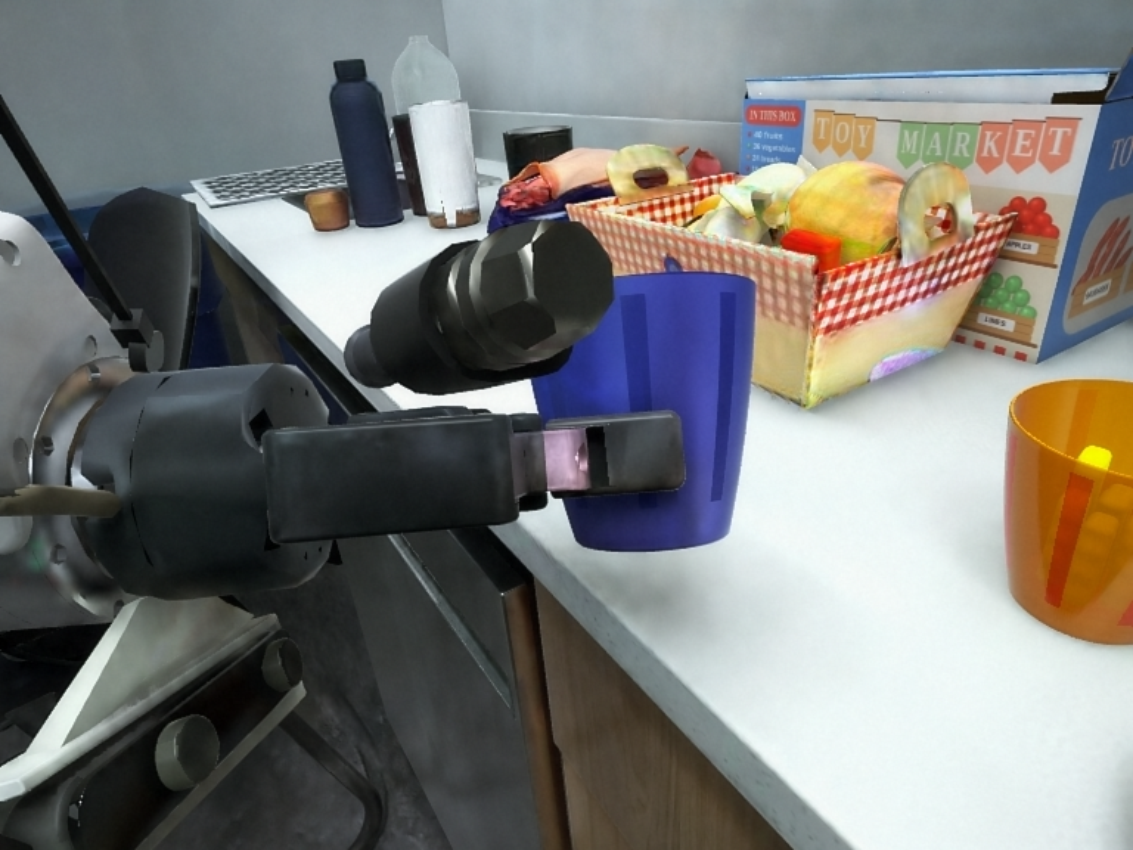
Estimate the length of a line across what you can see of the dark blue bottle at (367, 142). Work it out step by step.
Physical size ≈ 7.0 cm
Edges: (339, 148), (389, 138)
Size in the image = √((389 - 339)² + (148 - 138)²) = 51 px
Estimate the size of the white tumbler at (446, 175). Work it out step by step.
Physical size ≈ 16.0 cm
Edges: (437, 102), (453, 228)
Size in the image = √((453 - 437)² + (228 - 102)²) = 127 px
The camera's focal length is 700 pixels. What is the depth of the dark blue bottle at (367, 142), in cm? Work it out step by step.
Depth = focal length × physical size / size in the image = 700 × 7.0 / 51 = 96.1 cm
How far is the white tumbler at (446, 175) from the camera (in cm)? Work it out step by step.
Depth = focal length × physical size / size in the image = 700 × 16.0 / 127 = 88.2 cm
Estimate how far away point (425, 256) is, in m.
0.861
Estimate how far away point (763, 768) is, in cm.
23.3
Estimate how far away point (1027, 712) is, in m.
0.239
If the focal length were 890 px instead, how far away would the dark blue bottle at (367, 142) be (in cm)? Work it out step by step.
Depth = focal length × physical size / size in the image = 890 × 7.0 / 51 = 122.2 cm
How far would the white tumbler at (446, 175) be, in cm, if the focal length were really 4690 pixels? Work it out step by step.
Depth = focal length × physical size / size in the image = 4690 × 16.0 / 127 = 590.9 cm
